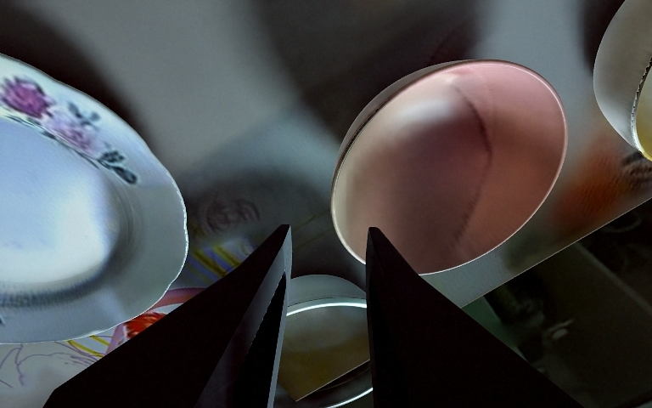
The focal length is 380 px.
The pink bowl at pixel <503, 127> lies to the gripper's right.
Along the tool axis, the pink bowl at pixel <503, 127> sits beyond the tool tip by 87 mm.
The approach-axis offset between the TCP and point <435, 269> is 52 mm.
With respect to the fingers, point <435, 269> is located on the right.
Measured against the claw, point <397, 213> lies right.
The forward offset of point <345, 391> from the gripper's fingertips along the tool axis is 49 mm.
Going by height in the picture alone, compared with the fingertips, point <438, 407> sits lower.
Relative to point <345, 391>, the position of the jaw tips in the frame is higher.
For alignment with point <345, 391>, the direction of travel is right.
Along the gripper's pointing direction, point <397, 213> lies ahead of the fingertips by 79 mm.
